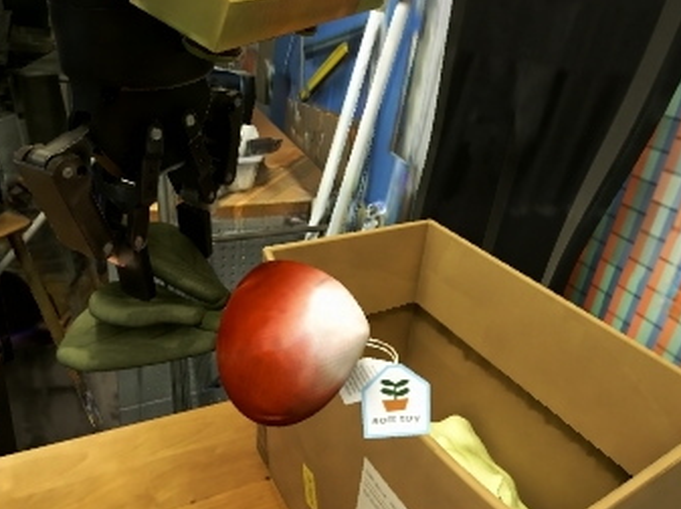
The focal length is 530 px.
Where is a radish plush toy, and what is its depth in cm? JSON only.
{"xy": [306, 352], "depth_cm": 24.1}
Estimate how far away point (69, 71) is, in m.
0.241
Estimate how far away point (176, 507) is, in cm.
64.3
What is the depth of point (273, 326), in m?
0.239
